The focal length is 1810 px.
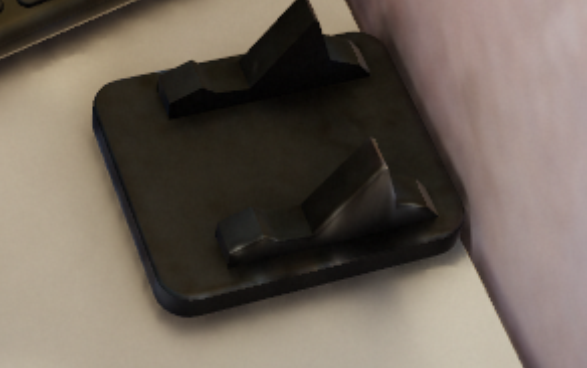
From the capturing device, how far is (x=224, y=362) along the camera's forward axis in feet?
1.908

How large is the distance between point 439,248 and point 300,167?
0.054 metres

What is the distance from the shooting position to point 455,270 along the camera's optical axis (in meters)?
0.612

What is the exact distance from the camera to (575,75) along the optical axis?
51.5cm

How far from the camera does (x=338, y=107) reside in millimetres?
629

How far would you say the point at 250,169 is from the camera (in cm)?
60.9

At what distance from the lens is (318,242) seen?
1.944ft

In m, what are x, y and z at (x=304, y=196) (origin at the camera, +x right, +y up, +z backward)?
(0.004, -0.004, -0.606)

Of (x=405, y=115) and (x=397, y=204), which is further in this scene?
(x=405, y=115)

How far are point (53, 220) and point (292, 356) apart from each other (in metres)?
0.093

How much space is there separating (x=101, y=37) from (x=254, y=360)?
0.141m

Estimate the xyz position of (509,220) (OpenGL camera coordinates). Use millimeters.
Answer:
(69, -12, -581)

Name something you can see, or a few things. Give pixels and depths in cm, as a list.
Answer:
- black phone stand [302, 143]: 61.8 cm

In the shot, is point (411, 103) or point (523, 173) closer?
point (523, 173)

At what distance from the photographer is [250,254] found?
0.583m

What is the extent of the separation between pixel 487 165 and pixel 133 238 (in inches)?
4.68

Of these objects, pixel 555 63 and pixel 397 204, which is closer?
pixel 555 63

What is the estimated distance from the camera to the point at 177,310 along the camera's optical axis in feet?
1.918
